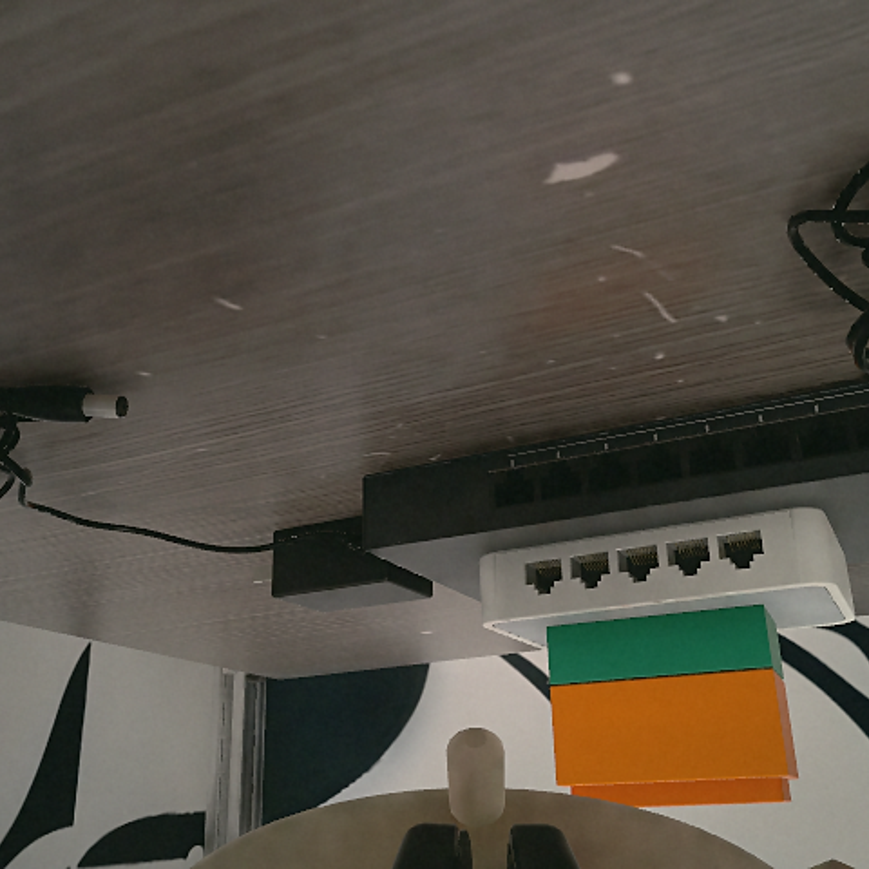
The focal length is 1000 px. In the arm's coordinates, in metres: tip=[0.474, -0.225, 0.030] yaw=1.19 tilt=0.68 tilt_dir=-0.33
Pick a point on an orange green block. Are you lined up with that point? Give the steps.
Orange green block: pixel (614, 659)
Going straight down, the gripper lands at: (452, 15)
Gap right in the picture ≈ 0.041 m
Gap up in the picture ≈ -0.192 m
Picture right, in the arm's axes = (cos(yaw), sin(yaw)) = (cos(1.19), sin(1.19)) = (0.372, 0.928)
Picture up, in the arm's axes = (-sin(yaw), cos(yaw)) = (-0.928, 0.372)
Move = gap right × picture right + gap up × picture up = 0.041 × (0.372, 0.928) + (-0.192) × (-0.928, 0.372) = (0.193, -0.033) m
Target = tip + move = (0.474, -0.225) + (0.193, -0.033) = (0.667, -0.258) m
Length of the move = √(0.193² + (-0.033)²) = 0.196 m
Lined up (within 0.02 m)? 0.196 ≥ 0.02, so no
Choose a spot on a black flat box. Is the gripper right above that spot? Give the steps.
Black flat box: pixel (761, 464)
Going straight down, the gripper lands at: (452, 15)
Gap right in the picture ≈ 0.079 m
Gap up in the picture ≈ -0.149 m
Picture right, in the arm's axes = (cos(yaw), sin(yaw)) = (cos(1.19), sin(1.19)) = (0.372, 0.928)
Picture up, in the arm's axes = (-sin(yaw), cos(yaw)) = (-0.928, 0.372)
Move = gap right × picture right + gap up × picture up = 0.079 × (0.372, 0.928) + (-0.149) × (-0.928, 0.372) = (0.168, 0.018) m
Target = tip + move = (0.474, -0.225) + (0.168, 0.018) = (0.642, -0.207) m
Length of the move = √(0.168² + 0.018²) = 0.169 m
Lined up (within 0.02 m)? 0.169 ≥ 0.02, so no
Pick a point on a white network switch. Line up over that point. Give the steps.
White network switch: pixel (672, 569)
Going straight down, the gripper lands at: (452, 15)
Gap right in the picture ≈ 0.056 m
Gap up in the picture ≈ -0.167 m
Picture right, in the arm's axes = (cos(yaw), sin(yaw)) = (cos(1.19), sin(1.19)) = (0.372, 0.928)
Picture up, in the arm's axes = (-sin(yaw), cos(yaw)) = (-0.928, 0.372)
Move = gap right × picture right + gap up × picture up = 0.056 × (0.372, 0.928) + (-0.167) × (-0.928, 0.372) = (0.176, -0.010) m
Target = tip + move = (0.474, -0.225) + (0.176, -0.010) = (0.650, -0.235) m
Length of the move = √(0.176² + (-0.010)²) = 0.176 m
Lined up before the move (within 0.02 m)? 0.176 ≥ 0.02, so no
